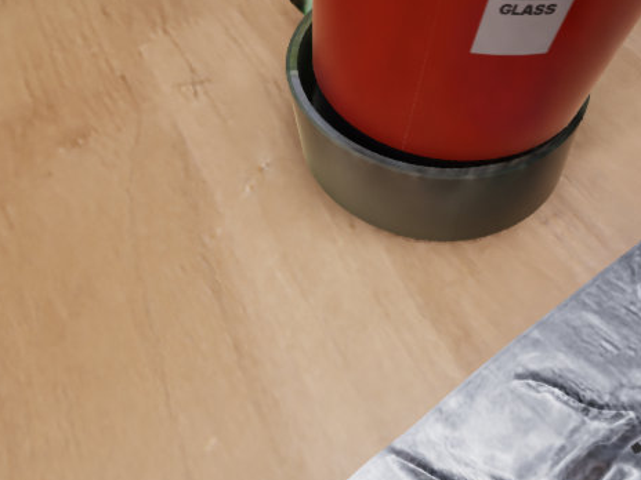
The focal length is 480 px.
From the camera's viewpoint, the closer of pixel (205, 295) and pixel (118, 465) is pixel (118, 465).
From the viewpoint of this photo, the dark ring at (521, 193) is 127 mm away.
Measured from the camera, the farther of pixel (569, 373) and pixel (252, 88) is pixel (252, 88).
